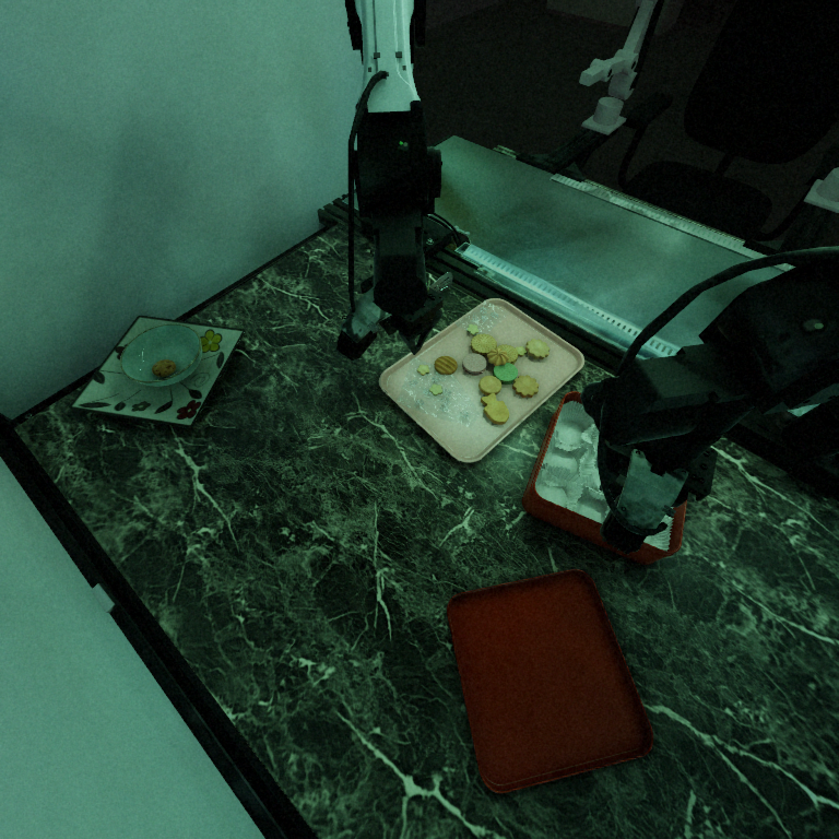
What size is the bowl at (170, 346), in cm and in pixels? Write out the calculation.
Real size ≈ 12.7 cm
Edge pixels: (120, 361), (202, 349)
Size in pixels = sqrt((202 - 120)^2 + (361 - 349)^2) = 83 px
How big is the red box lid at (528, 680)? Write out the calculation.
Real size ≈ 19.0 cm
Edge pixels: (463, 697), (623, 657)
Size in pixels = sqrt((623 - 463)^2 + (697 - 657)^2) = 165 px
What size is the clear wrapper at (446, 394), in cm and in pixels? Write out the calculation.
Real size ≈ 12.3 cm
Edge pixels: (404, 380), (473, 404)
Size in pixels = sqrt((473 - 404)^2 + (404 - 380)^2) = 73 px
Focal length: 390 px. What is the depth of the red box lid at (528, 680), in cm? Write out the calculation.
Depth = focal length * real size / size in pixels = 390 * 19.0 / 165 = 44.9 cm
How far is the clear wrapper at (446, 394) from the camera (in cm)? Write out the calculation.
Depth = focal length * real size / size in pixels = 390 * 12.3 / 73 = 65.7 cm
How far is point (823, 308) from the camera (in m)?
0.25
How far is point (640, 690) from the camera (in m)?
0.44
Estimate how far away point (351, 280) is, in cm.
47.0
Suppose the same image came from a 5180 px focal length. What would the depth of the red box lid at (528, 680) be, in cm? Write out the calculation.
Depth = focal length * real size / size in pixels = 5180 * 19.0 / 165 = 596.5 cm
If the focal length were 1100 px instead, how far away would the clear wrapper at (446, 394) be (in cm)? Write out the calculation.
Depth = focal length * real size / size in pixels = 1100 * 12.3 / 73 = 185.3 cm
